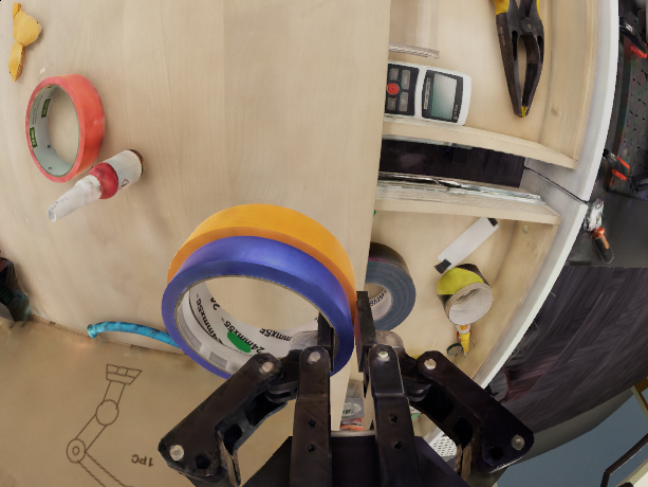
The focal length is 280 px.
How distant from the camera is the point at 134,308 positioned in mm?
271

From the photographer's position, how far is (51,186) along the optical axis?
7.53 inches

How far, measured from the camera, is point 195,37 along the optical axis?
141 millimetres

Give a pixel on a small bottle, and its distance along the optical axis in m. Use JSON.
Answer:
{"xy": [108, 174], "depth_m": 0.147}

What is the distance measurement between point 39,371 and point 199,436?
1.379 feet

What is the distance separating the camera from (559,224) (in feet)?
0.947

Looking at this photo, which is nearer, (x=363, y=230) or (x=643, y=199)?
(x=363, y=230)

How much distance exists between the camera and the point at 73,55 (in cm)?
13.1

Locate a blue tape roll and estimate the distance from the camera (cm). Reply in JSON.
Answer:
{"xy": [303, 269], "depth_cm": 11.1}

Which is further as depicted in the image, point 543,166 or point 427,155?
point 427,155

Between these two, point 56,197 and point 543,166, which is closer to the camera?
point 56,197

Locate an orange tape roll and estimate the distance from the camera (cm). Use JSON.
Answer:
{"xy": [282, 230], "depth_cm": 11.7}

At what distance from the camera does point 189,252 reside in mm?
122

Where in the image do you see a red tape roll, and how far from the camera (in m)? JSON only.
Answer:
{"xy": [91, 146], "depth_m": 0.160}

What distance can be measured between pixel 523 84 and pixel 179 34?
1.286ft

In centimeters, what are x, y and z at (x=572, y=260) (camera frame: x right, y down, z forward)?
(44.3, 3.0, 36.6)

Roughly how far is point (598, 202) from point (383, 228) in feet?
1.223

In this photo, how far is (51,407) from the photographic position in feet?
0.636

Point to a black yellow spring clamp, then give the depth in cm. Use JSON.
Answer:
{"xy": [528, 20], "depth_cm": 19.8}

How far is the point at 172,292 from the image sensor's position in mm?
113

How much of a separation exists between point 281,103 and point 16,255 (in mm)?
448

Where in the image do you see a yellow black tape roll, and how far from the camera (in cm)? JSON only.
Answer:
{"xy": [458, 278], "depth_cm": 39.6}

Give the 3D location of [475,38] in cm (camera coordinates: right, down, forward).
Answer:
(18.2, -25.0, 24.6)
